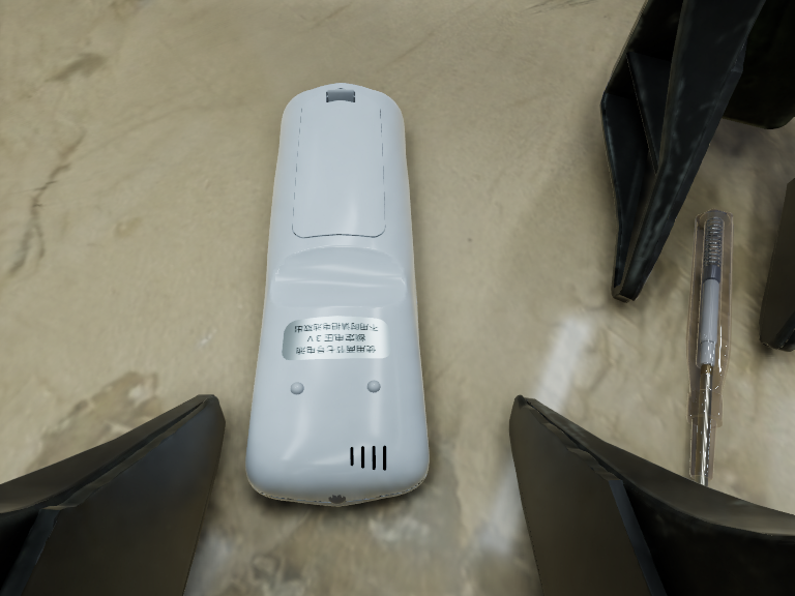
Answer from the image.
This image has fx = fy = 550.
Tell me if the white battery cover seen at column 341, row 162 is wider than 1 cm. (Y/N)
Y.

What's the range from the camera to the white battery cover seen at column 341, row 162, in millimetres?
About 173 mm.

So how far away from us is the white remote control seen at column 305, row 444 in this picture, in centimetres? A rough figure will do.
About 13 cm.

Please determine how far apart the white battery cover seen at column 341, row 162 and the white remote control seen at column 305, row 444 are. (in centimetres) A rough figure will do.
About 9 cm.

